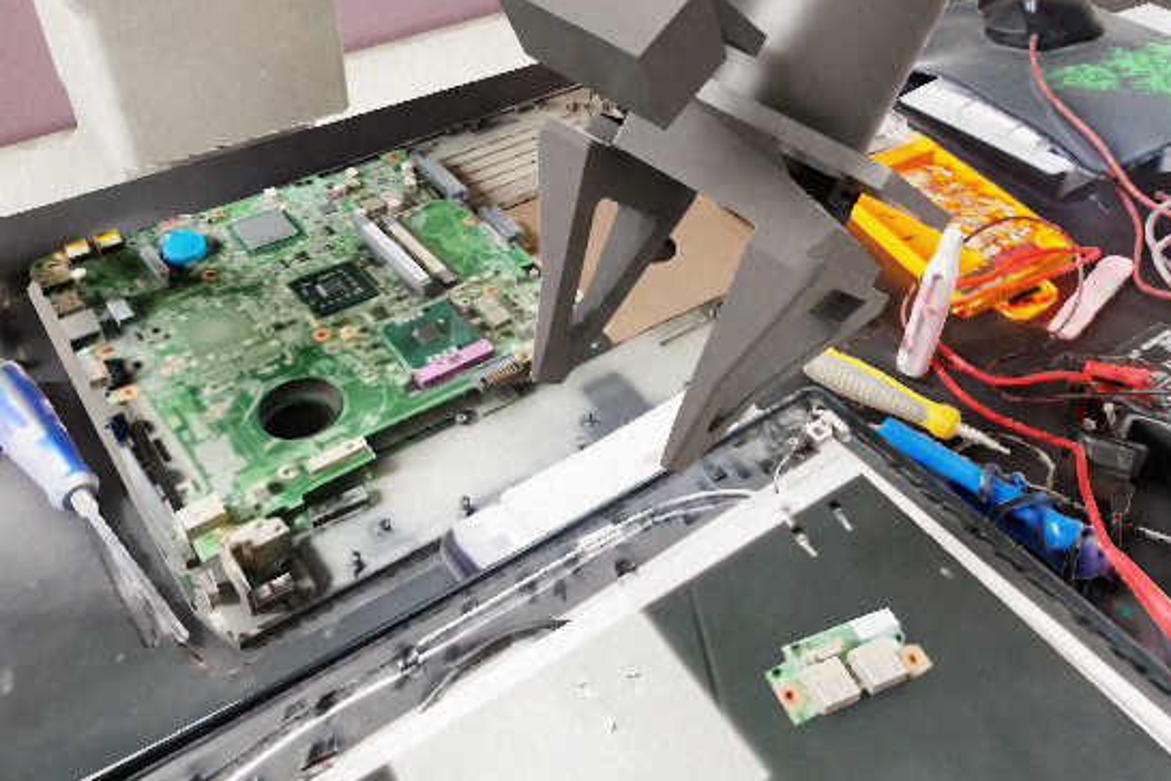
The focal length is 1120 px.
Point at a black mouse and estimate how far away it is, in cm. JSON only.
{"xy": [1006, 13], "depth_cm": 76.0}
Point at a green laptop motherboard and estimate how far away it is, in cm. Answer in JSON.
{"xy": [449, 299], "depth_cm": 53.4}
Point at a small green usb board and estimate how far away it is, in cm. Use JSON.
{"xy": [807, 681], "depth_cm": 35.5}
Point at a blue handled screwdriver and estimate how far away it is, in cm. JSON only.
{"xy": [33, 443], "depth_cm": 44.8}
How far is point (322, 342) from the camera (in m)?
0.512
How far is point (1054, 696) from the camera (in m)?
0.362
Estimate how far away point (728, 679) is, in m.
0.359
